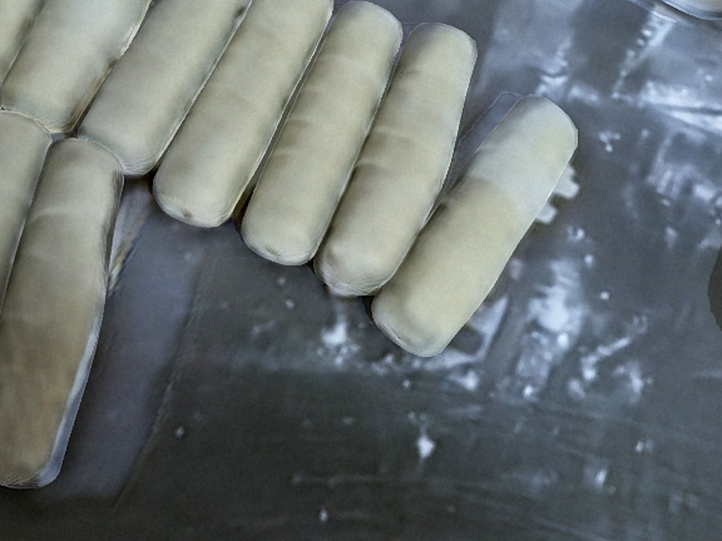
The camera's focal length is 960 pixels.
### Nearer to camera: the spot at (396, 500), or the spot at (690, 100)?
the spot at (396, 500)

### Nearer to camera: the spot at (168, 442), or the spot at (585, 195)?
the spot at (168, 442)

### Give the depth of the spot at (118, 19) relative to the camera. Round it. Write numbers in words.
thirty-one centimetres

